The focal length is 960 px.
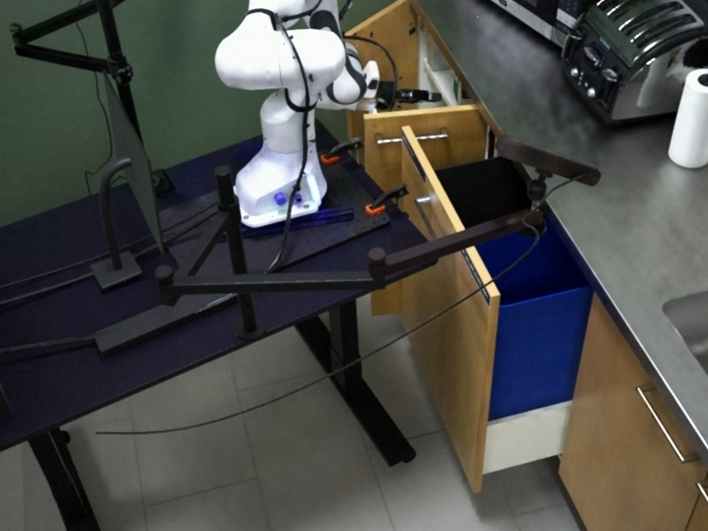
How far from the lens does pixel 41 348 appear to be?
1.901 meters

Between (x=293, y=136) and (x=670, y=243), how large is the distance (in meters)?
0.789

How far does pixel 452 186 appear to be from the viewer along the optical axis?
235.7 cm

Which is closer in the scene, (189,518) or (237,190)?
(237,190)

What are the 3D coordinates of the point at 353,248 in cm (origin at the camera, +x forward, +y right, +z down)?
(206.6, -0.1, -3.6)

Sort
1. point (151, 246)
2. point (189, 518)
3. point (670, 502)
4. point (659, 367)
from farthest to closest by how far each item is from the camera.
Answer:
point (189, 518) → point (151, 246) → point (670, 502) → point (659, 367)

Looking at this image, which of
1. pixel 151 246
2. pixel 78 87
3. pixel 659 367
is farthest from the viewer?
pixel 78 87

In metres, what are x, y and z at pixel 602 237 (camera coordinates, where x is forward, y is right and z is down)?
(1.908, 0.498, -0.055)

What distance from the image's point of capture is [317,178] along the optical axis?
2.074 meters

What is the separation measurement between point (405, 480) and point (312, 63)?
1.196 m

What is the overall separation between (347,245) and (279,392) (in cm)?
81.9

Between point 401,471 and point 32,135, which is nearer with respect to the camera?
point 401,471

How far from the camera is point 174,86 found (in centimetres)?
275.2

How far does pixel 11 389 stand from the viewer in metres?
1.830

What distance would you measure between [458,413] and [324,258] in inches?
22.36

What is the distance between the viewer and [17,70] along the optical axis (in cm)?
258.9

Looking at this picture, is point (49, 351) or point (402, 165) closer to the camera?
point (49, 351)

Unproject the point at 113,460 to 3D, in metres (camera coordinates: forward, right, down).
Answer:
(2.610, -0.656, 0.533)

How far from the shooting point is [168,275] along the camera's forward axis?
1496 mm

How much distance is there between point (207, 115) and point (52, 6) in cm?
54.7

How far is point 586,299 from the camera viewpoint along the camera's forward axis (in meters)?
2.040

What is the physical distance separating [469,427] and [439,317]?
270 millimetres

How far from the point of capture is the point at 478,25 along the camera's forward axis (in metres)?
2.499
